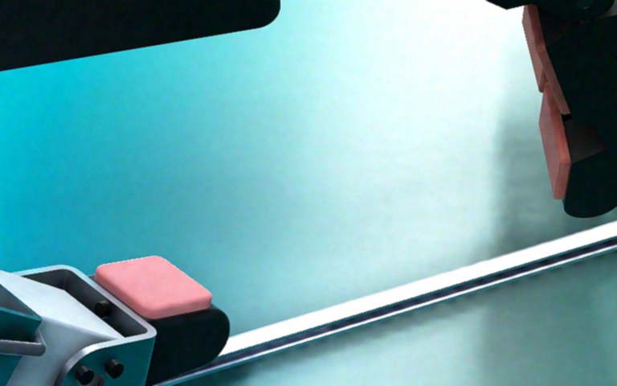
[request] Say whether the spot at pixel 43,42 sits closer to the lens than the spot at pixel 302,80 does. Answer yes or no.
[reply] Yes
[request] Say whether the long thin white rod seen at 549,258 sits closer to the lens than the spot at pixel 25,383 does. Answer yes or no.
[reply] No
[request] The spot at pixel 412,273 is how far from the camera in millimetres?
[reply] 503 mm
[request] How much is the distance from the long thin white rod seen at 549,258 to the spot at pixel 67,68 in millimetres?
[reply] 157 mm
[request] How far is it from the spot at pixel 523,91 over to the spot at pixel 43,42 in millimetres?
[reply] 201 mm
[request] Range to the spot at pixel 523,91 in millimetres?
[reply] 553 mm
